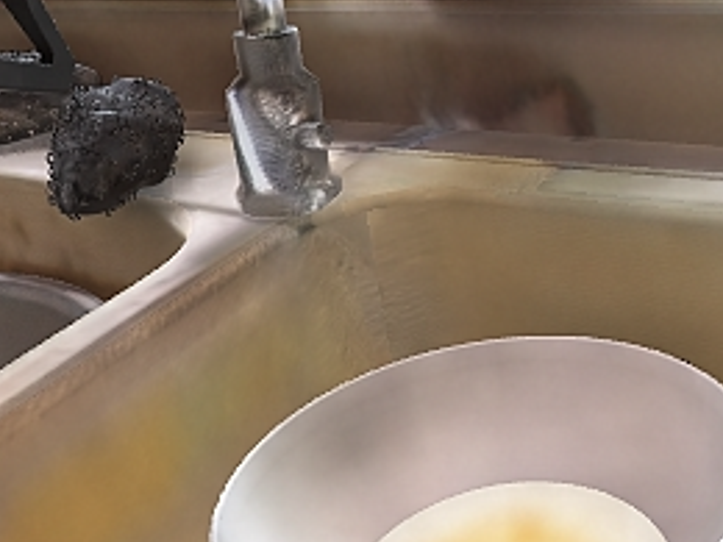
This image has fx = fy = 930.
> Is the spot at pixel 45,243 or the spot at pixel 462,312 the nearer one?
It looks like the spot at pixel 462,312 is nearer.
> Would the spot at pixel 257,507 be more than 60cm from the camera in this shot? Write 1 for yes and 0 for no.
0
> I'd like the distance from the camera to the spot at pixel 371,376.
It's about 34.3cm away.
